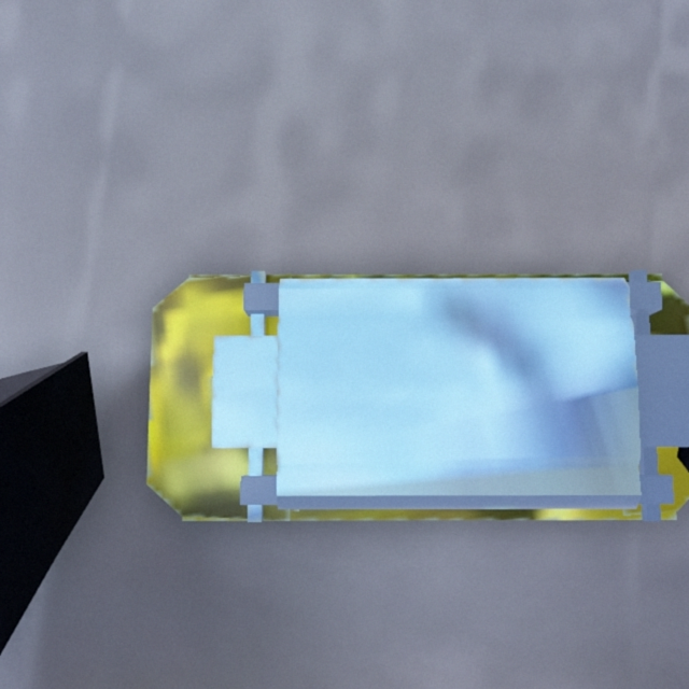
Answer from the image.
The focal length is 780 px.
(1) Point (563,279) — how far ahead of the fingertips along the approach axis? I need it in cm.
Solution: approximately 0.7 centimeters
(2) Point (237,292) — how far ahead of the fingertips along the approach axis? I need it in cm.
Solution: approximately 1.0 centimeters
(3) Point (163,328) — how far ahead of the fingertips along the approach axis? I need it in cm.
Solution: approximately 0.8 centimeters
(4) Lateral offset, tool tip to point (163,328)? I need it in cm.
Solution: left 2.6 centimeters
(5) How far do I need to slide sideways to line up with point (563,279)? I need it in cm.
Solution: right 1.9 centimeters
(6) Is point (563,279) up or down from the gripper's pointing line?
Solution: up
